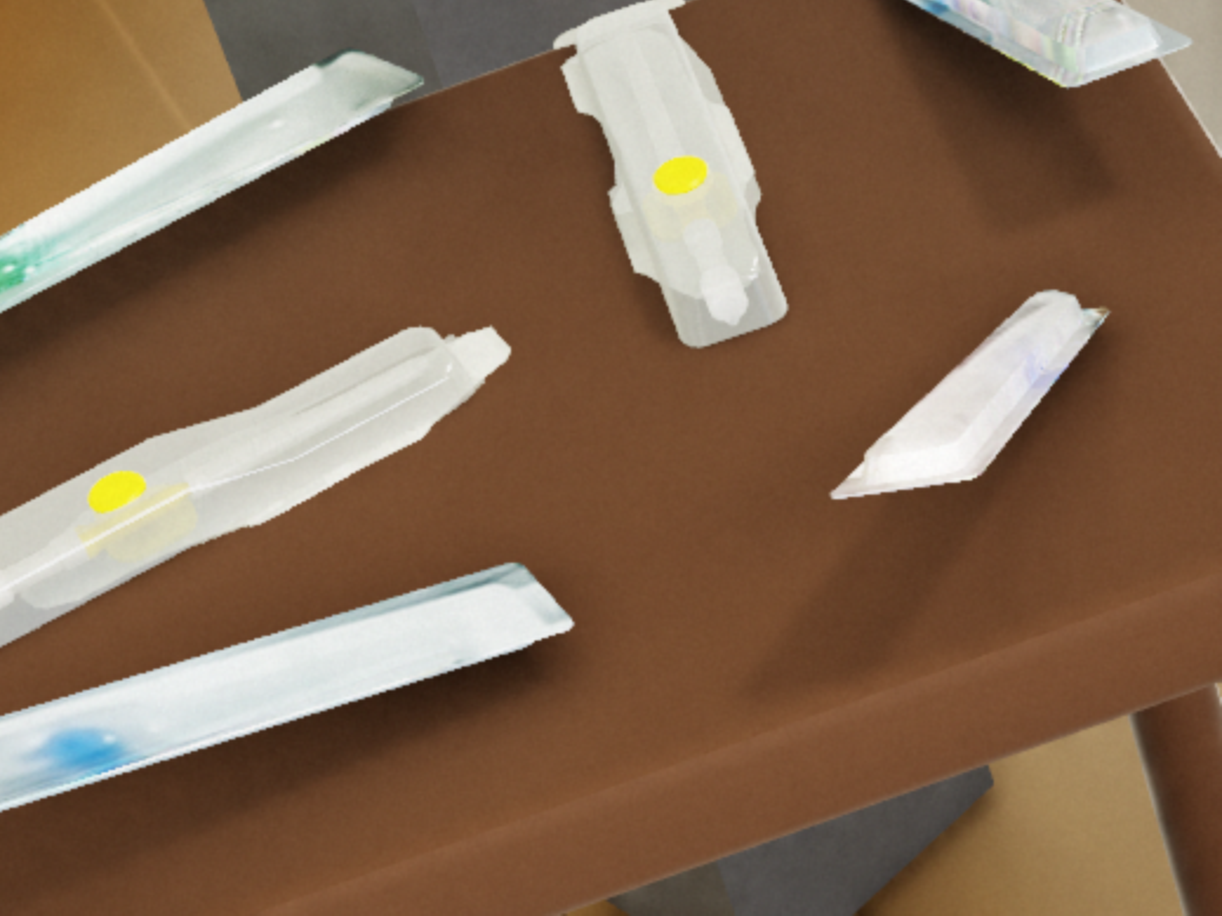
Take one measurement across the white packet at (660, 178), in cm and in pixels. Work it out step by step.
Actual span ~ 3.1 cm
Edge pixels: (609, 197), (745, 148)
Span in pixels = sqrt((745 - 609)**2 + (197 - 148)**2) = 145 px
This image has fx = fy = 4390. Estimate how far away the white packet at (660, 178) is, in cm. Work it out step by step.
Distance from the camera = focal length * actual span / span in pixels = 4390 * 3.1 / 145 = 93.9 cm
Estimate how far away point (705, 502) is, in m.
0.86
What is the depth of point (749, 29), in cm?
97.3
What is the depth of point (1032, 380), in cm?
81.6
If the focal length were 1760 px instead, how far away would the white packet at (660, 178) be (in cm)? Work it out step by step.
Distance from the camera = focal length * actual span / span in pixels = 1760 * 3.1 / 145 = 37.6 cm
